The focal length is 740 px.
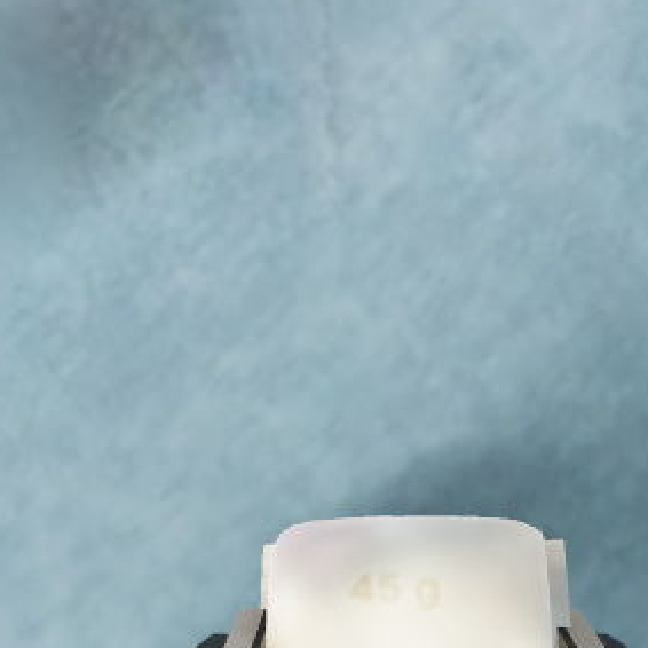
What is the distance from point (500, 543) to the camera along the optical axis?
4.86 inches

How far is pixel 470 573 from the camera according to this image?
119 millimetres

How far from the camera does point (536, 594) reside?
123mm

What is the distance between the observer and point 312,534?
13.4cm

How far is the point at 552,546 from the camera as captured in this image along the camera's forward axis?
0.464ft

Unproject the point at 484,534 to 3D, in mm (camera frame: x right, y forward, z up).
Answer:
(28, 125, -39)

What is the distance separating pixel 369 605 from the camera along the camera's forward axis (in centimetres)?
11.9

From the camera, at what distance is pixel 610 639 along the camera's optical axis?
13.7cm

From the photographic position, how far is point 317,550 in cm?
12.8

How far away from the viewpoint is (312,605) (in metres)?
0.123
